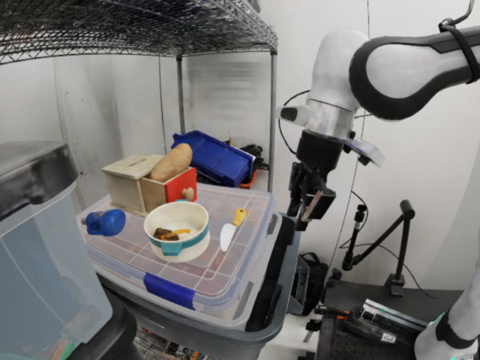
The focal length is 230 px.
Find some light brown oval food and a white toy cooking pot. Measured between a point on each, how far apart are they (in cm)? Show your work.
Light brown oval food: at (163, 172), depth ~ 48.4 cm
White toy cooking pot: at (198, 219), depth ~ 46.2 cm
Offset in the image plane ~ 13.0 cm
Depth offset = 48.4 - 46.2 = 2.2 cm
Distance = sqrt(offset in the image plane**2 + depth offset**2) = sqrt(13.0**2 + 2.2**2) = 13.2 cm
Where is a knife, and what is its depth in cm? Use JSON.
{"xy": [236, 222], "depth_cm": 48.0}
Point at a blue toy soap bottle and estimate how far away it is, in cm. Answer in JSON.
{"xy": [93, 222], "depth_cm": 42.3}
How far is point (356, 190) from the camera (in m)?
1.085
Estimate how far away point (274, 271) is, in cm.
72.9
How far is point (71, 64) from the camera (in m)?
0.929
